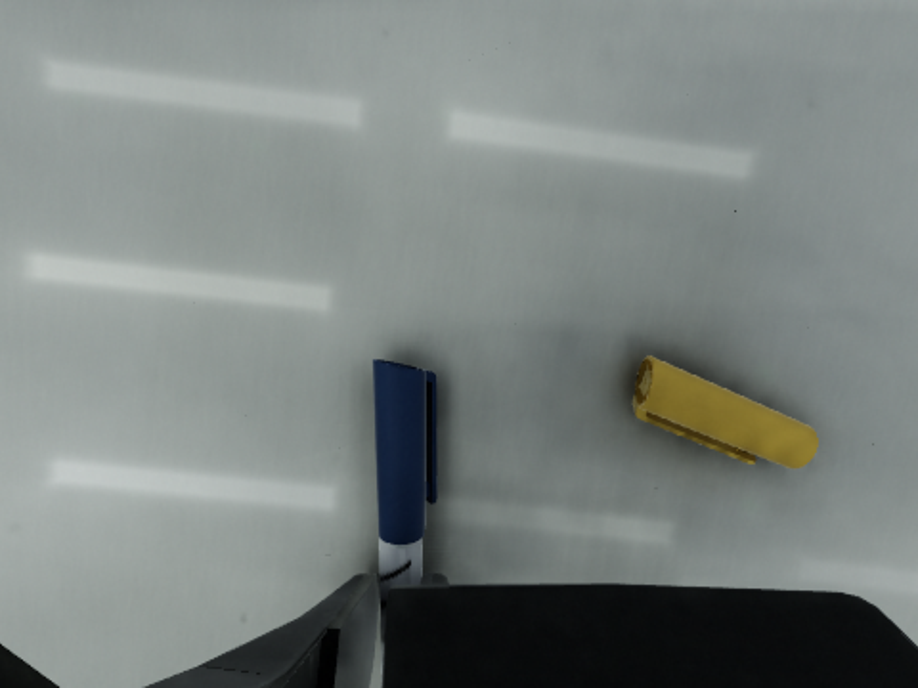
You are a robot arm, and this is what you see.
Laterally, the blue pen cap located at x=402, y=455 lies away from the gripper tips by 0.1 centimetres to the right.
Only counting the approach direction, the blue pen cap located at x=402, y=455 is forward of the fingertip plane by 0.5 centimetres.
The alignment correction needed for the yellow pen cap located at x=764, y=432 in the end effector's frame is 8.1 centimetres to the right and 3.3 centimetres up.
